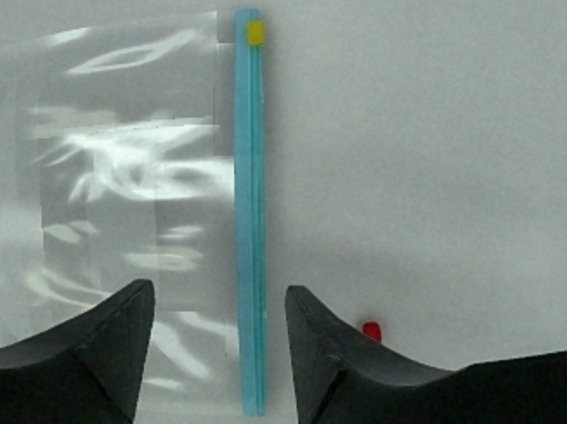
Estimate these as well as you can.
**Please say distance from gripper finger tip until the spot at pixel [496, 122]. Reply in plain English.**
187 mm away.

